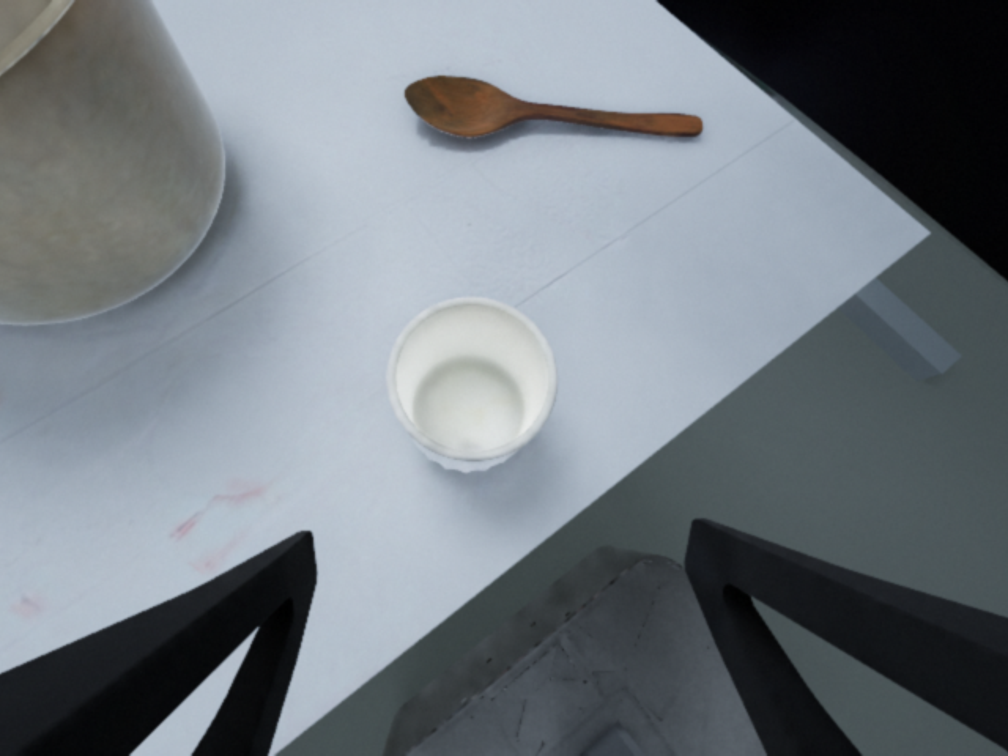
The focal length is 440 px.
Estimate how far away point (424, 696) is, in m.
0.672
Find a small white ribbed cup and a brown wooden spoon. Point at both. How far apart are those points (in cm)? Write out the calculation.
Small white ribbed cup: at (506, 381), depth ≈ 22.5 cm
Brown wooden spoon: at (446, 112), depth ≈ 27.9 cm
Difference across the image ≈ 17.4 cm
Depth difference = 27.9 - 22.5 = 5.4 cm
Distance = sqrt(difference across the image^2 + depth difference^2) = sqrt(17.4^2 + 5.4^2) = 18.2 cm
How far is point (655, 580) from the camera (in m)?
0.592
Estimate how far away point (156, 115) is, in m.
0.184
